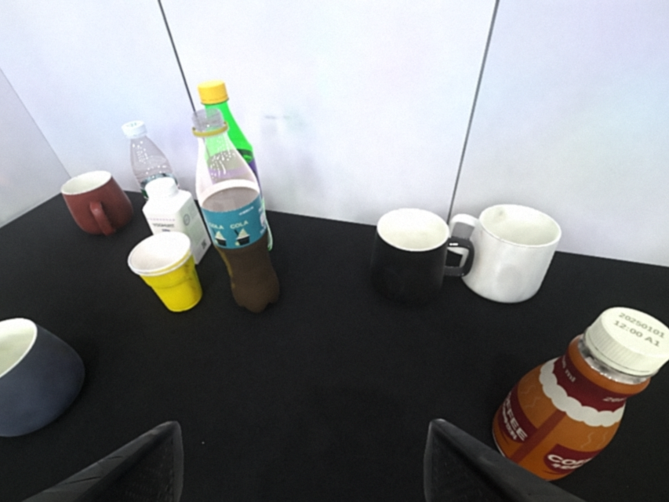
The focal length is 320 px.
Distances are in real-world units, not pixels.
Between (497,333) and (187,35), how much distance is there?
0.551 m

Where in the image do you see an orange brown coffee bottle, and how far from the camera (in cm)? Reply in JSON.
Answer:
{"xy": [579, 416], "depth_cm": 21.5}

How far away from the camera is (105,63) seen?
1.589 ft

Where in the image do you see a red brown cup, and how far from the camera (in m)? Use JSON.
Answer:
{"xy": [93, 197], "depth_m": 0.503}

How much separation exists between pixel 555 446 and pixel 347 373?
179 millimetres

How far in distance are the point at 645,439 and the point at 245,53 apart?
0.591 metres

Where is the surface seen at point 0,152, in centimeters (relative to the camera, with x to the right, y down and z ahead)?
(-64.8, -19.0, 57.1)

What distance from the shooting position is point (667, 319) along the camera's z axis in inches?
15.44

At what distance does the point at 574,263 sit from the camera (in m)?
0.463

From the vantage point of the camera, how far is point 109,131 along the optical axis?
0.575 metres

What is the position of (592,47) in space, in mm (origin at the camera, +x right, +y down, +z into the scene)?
(249, -199, 334)

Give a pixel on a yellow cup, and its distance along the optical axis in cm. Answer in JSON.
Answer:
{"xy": [179, 282], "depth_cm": 38.1}

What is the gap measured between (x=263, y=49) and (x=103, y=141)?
409 mm

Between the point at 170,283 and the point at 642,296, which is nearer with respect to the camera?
the point at 170,283

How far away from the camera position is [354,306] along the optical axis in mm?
415

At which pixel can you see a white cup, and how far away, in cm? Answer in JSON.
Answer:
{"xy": [500, 256], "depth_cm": 37.6}

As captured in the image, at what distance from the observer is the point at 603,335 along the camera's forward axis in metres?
0.189

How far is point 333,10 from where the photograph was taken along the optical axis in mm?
367

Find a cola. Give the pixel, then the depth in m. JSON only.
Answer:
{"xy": [245, 230], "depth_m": 0.318}

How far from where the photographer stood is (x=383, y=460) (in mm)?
285

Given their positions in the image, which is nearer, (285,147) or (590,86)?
(590,86)

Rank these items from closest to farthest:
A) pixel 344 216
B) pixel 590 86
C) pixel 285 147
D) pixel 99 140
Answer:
pixel 590 86 < pixel 285 147 < pixel 344 216 < pixel 99 140
